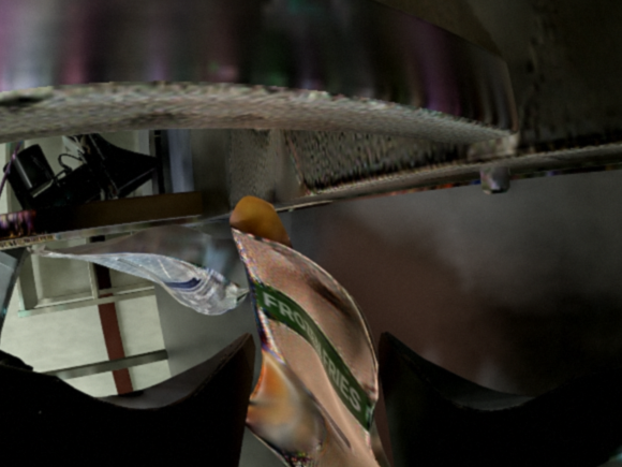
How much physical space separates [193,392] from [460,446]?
0.060m

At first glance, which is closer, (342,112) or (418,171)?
(342,112)

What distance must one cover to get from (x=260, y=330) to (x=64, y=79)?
22.3 cm

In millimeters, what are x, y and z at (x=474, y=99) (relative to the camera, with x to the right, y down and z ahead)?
(39, -33, 80)

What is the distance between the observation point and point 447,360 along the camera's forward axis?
146mm

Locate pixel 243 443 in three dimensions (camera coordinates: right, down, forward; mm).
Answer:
(-87, 273, 423)

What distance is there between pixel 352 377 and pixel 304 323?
0.176 feet

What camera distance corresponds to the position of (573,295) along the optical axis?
0.098m

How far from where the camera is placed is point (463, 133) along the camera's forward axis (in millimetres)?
92

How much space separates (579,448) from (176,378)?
89 mm

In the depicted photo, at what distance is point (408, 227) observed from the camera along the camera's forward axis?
0.526 ft

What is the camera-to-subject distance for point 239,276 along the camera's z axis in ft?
1.044

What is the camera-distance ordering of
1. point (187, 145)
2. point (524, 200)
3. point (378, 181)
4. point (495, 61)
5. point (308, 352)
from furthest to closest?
1. point (187, 145)
2. point (308, 352)
3. point (378, 181)
4. point (524, 200)
5. point (495, 61)

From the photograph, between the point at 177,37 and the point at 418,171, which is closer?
the point at 177,37

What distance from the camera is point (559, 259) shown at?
10.2 centimetres

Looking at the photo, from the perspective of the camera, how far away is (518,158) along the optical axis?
9.7 centimetres

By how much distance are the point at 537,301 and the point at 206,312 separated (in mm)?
284

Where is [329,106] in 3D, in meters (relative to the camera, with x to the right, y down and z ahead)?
(0.003, -0.022, 0.063)

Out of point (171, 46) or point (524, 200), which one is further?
point (524, 200)

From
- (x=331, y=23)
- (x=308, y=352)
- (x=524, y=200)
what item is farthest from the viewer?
(x=308, y=352)

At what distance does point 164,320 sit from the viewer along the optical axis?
84.3 centimetres

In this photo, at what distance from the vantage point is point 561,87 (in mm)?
80

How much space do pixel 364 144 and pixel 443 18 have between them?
63 millimetres
